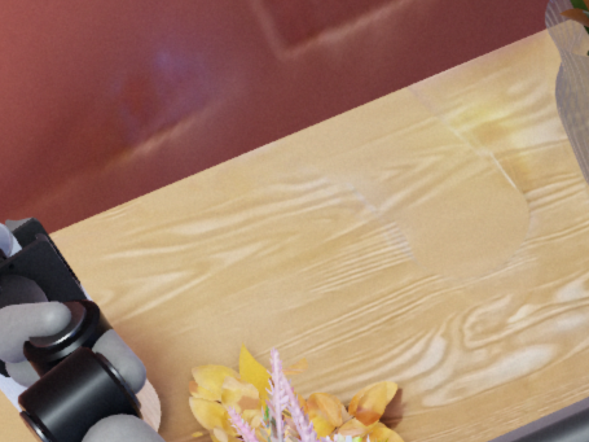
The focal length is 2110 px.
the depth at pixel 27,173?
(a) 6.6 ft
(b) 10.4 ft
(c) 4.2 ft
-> a
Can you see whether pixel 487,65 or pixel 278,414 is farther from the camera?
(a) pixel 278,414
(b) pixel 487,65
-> b
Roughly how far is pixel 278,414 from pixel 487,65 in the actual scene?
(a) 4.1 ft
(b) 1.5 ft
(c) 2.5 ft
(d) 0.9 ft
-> b
